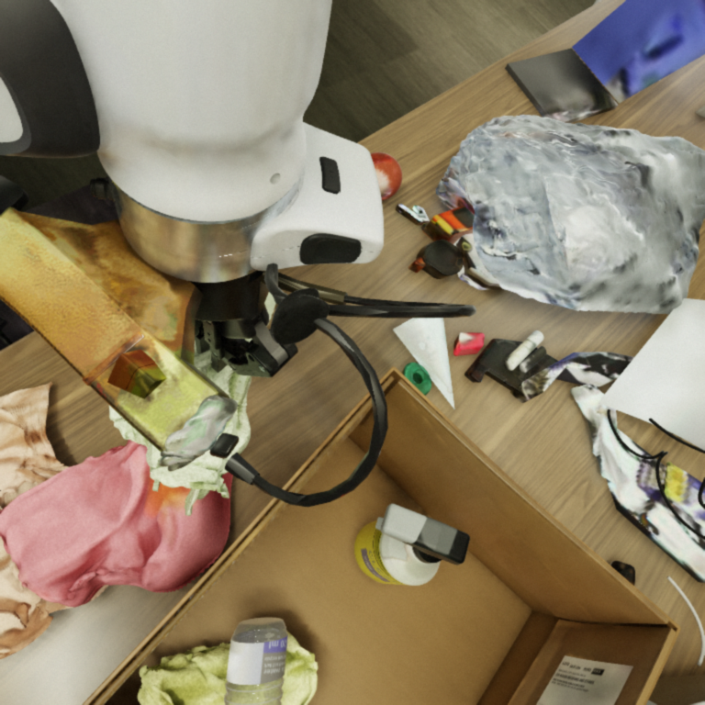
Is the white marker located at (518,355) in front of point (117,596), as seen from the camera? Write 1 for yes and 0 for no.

0

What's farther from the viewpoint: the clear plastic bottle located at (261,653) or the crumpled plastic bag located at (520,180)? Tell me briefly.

The crumpled plastic bag is deeper.

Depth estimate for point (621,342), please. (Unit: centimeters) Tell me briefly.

It's roughly 94.1 cm from the lens.

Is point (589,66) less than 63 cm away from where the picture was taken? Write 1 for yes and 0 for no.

0

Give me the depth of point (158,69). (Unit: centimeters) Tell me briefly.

The depth is 15.1 cm.

